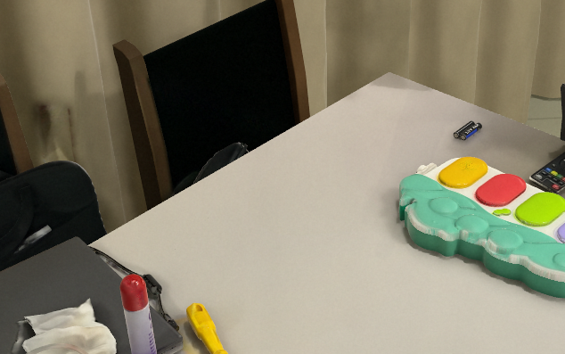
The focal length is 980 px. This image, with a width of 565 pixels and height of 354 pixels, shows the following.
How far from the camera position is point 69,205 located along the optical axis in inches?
61.35

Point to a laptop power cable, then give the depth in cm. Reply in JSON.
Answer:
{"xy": [156, 289], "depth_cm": 117.6}

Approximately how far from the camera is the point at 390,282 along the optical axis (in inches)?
46.74

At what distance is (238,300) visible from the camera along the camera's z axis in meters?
1.171

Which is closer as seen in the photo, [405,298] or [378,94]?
[405,298]

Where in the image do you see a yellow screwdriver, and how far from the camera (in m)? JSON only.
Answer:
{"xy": [203, 330], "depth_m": 1.101}

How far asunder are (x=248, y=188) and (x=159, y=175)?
0.962 ft

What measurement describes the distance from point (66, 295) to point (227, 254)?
0.208 meters

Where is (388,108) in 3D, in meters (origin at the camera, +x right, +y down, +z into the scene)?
(0.164, -0.107, 1.531)

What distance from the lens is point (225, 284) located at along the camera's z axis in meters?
1.197

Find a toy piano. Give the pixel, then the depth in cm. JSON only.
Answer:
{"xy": [465, 210], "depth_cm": 124.4}

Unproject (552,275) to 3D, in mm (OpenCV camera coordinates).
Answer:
(313, 114, 1137)

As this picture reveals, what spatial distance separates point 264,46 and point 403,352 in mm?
792

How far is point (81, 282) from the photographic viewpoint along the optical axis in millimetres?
1180

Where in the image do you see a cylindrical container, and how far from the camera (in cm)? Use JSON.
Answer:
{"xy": [138, 338], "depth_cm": 100.8}

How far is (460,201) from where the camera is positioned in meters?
1.260

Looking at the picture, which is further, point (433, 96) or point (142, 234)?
point (433, 96)

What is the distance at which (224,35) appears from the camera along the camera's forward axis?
5.461 feet

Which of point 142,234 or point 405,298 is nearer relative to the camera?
point 405,298

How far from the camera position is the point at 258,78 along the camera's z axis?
174.4 centimetres

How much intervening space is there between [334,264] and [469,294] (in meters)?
0.169
